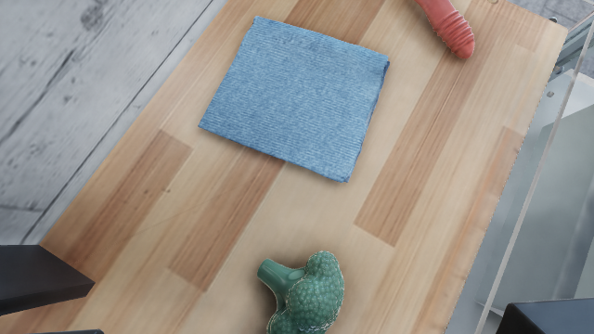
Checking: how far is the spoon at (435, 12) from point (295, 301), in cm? 21.7cm
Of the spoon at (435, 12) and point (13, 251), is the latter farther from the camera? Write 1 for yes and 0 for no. 0
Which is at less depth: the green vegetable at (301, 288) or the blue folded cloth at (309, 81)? the green vegetable
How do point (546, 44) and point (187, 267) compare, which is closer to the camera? point (187, 267)
